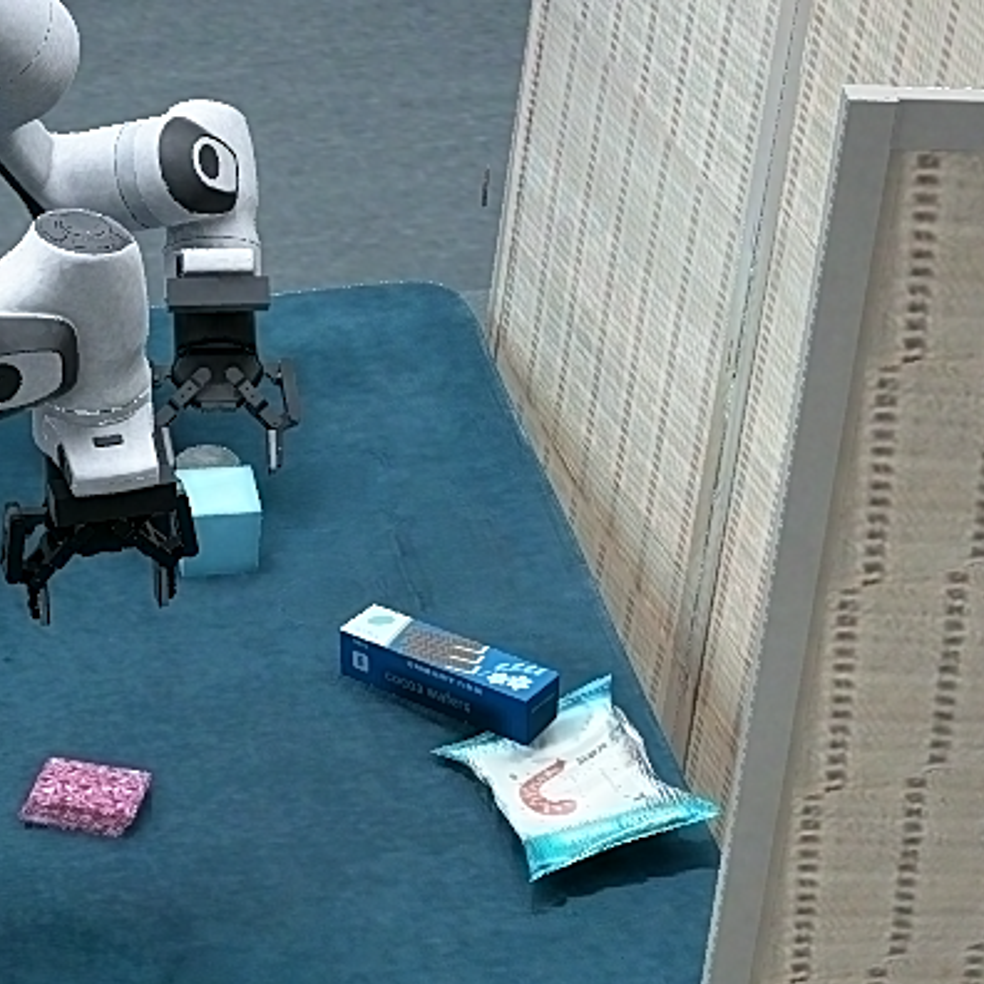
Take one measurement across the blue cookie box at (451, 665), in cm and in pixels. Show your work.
Physical span ~ 6.6 cm
Edge pixels: (435, 710), (462, 638)
Apparent span = sqrt((462 - 435)**2 + (710 - 638)**2) = 77 px
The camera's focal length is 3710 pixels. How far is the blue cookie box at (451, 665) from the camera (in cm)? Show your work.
Depth = focal length * physical span / apparent span = 3710 * 6.6 / 77 = 318.0 cm
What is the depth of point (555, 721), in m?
3.152
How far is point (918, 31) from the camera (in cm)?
289.4
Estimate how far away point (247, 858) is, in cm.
302.6
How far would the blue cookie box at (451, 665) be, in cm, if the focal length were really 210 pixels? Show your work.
Depth = focal length * physical span / apparent span = 210 * 6.6 / 77 = 18.0 cm
